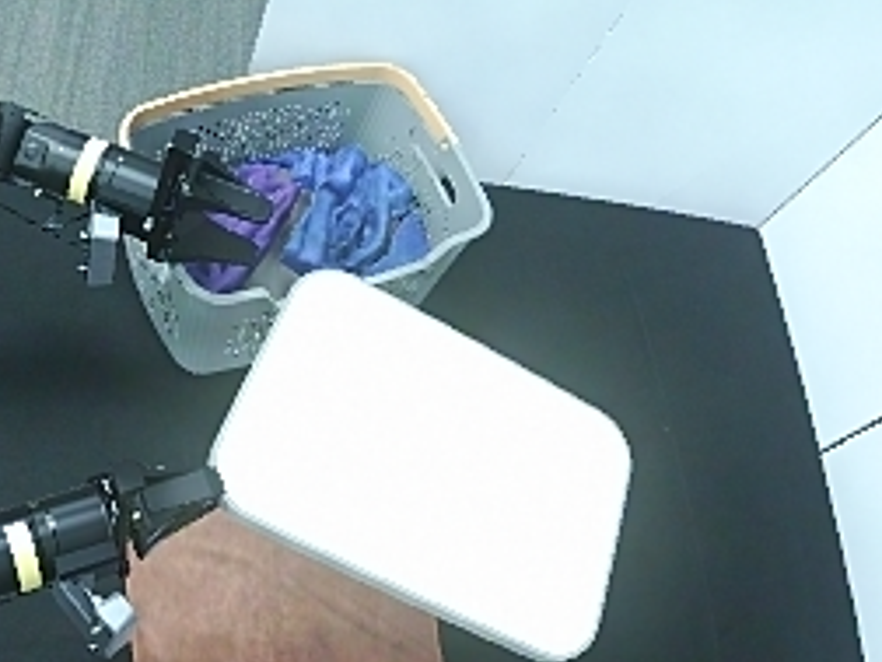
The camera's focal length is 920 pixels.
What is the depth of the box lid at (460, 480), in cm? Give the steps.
Actual size ≈ 34.2 cm
Opposite edges: (248, 374), (611, 556)
Size in the image = √((611 − 248)² + (556 − 374)²) = 406 px
Distance = focal length × actual size ÷ size in the image = 920 × 34.2 ÷ 406 = 77.5 cm
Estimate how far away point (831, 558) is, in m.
1.25
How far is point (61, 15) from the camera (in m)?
2.02
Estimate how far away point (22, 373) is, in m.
0.95
